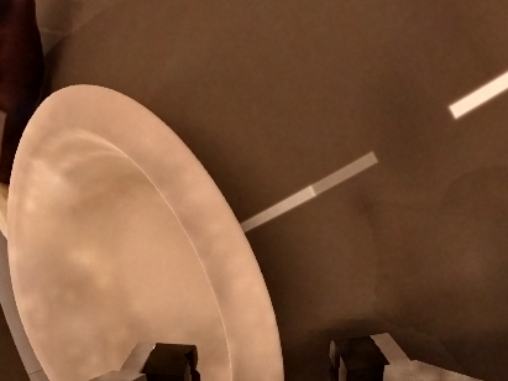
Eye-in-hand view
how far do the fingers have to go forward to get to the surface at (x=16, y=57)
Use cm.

Roughly 8.4 cm ahead of the tips.

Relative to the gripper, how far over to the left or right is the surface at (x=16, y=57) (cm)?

13.7 cm left, approximately.

